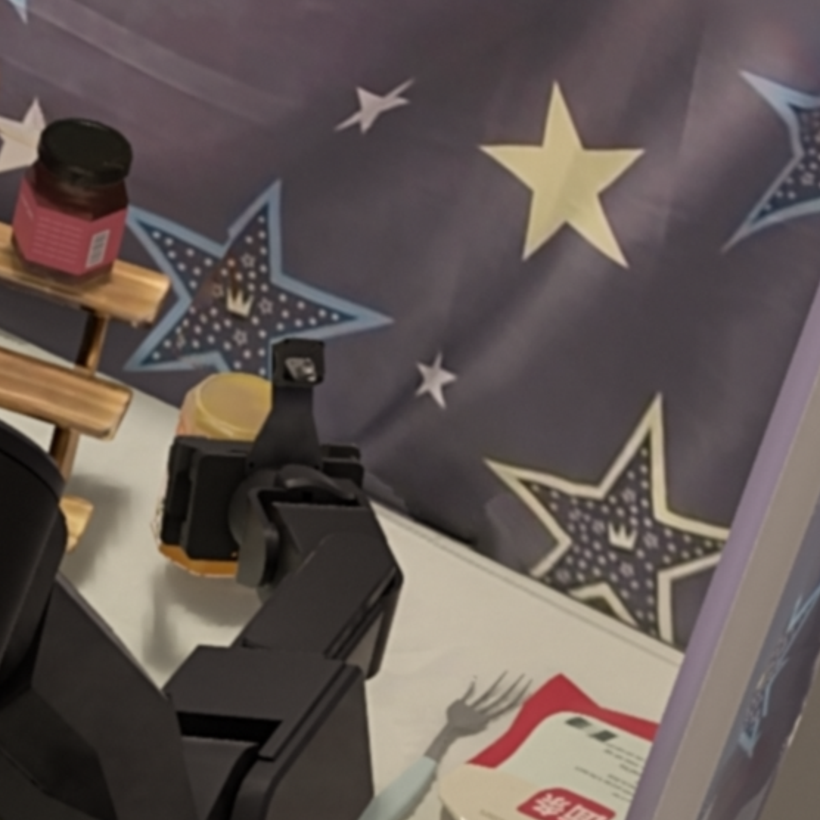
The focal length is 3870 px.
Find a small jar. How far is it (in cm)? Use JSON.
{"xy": [73, 219], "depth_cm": 229.5}
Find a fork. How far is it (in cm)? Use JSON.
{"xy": [406, 785], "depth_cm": 225.3}
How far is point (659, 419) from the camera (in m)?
2.38
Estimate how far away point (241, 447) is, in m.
2.26
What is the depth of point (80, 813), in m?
1.74
